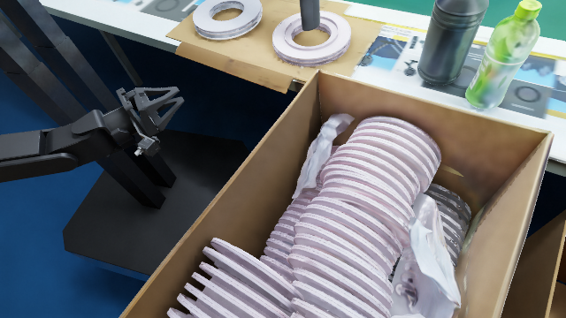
### For a two-finger grasp, how wide is the green drink bottle at 500,48? Tell me briefly.
The breadth of the green drink bottle at 500,48 is about 6.2 centimeters.

### So how far away from us is the pale grey ring at 210,26 in this picture? Tell me briefly.
The distance from the camera to the pale grey ring at 210,26 is 88.1 centimeters.

### What's the span of the green drink bottle at 500,48 along its longest direction? Tell me briefly.
The estimated length of the green drink bottle at 500,48 is 17.5 centimeters.

### I'd like the distance from the camera to the green drink bottle at 500,48. Tell me briefly.
The distance between the lens and the green drink bottle at 500,48 is 53.8 centimeters.

